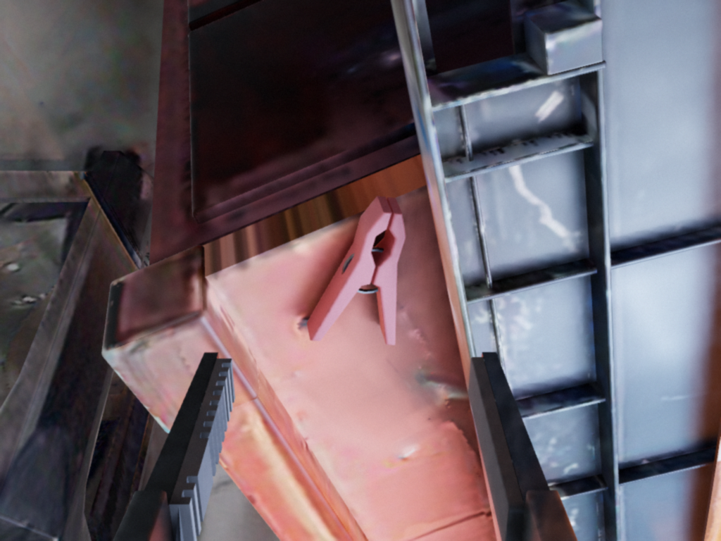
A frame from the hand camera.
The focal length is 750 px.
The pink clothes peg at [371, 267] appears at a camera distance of 235 millimeters.
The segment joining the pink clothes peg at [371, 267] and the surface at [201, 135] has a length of 116 millimeters.
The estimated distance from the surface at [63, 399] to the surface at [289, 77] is 426 millimeters.
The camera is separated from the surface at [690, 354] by 278 millimeters.
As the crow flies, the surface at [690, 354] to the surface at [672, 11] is 131 millimeters.
